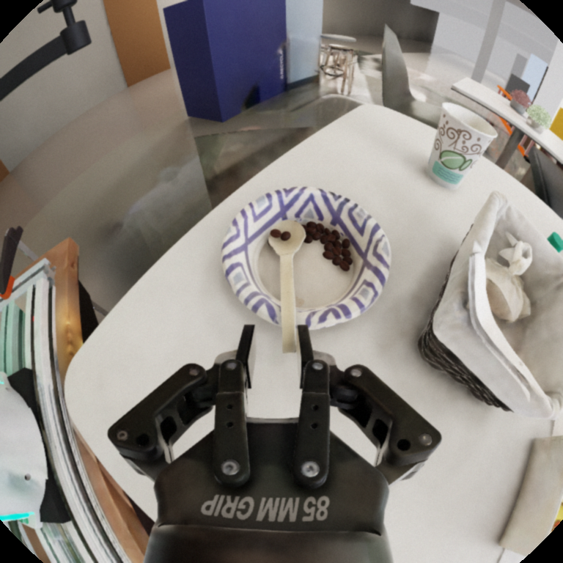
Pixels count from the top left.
viewer distance to the coffee cup near (446, 166):
28.1cm
distance from camera to the spoon near (297, 240):
24.7cm
the spot at pixel (446, 182) camera depth:
30.2cm
farther item, the spot at pixel (320, 448) vs the spot at pixel (64, 423):
The spot at pixel (64, 423)
farthest of the spot at pixel (474, 432) and the spot at pixel (67, 228):
The spot at pixel (67, 228)
